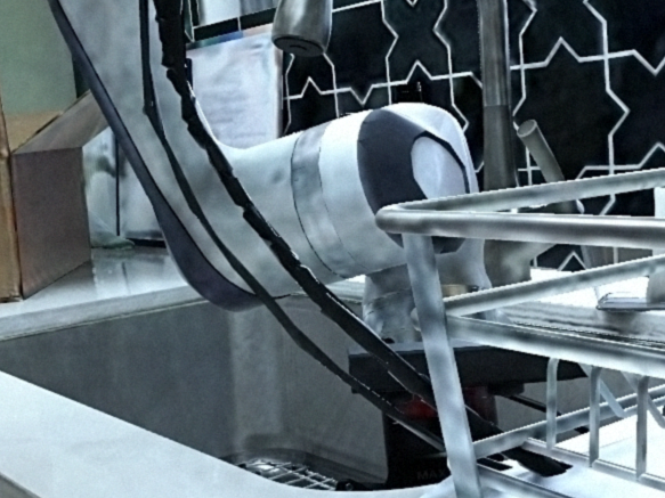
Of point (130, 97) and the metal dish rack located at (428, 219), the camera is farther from point (130, 97).
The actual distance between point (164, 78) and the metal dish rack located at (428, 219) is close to 28.3 cm.
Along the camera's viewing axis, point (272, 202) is 59.9 cm out.
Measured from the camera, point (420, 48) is 117.4 cm away.
